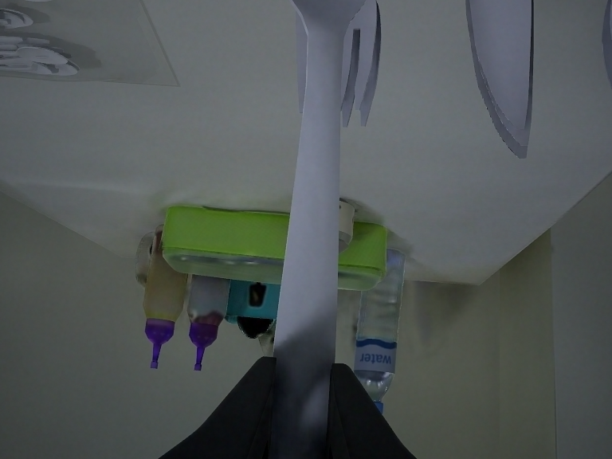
How far does the camera sit from the squeeze bottle at pixel (161,328)?
Approximately 86.7 centimetres.

At what distance from the camera does the green box at pixel (186,230) appear?
Approximately 80.2 centimetres.

Distance of the spot at (333,337) relative to the green box at pixel (186,230)?
Approximately 70.7 centimetres.

camera to the spot at (315,37) distance pls
Approximately 11.9 centimetres.

So is the white knives at pixel (510,29) further from the camera than 9.5 centimetres, would you say? (Y/N)
Y.

At what distance from the camera does the spot at (344,93) appear?
Approximately 17.1 centimetres.

Out of the spot at (175,304) and the spot at (333,337), which one is the farther away?
The spot at (175,304).

